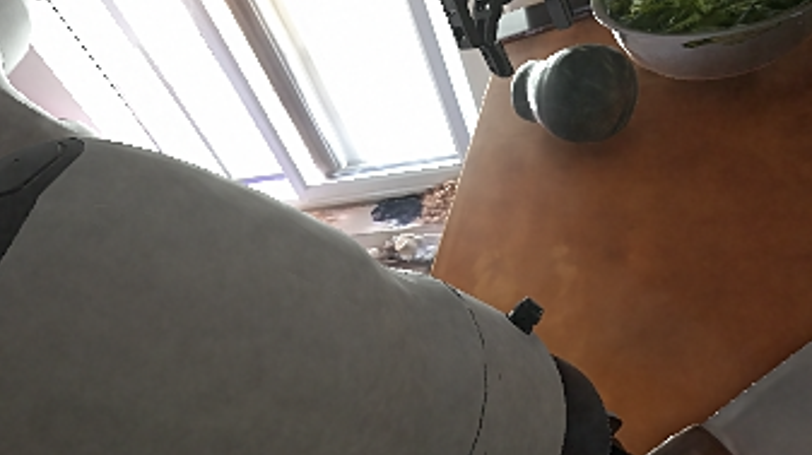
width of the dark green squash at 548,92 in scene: 90 millimetres
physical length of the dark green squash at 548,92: 131 millimetres
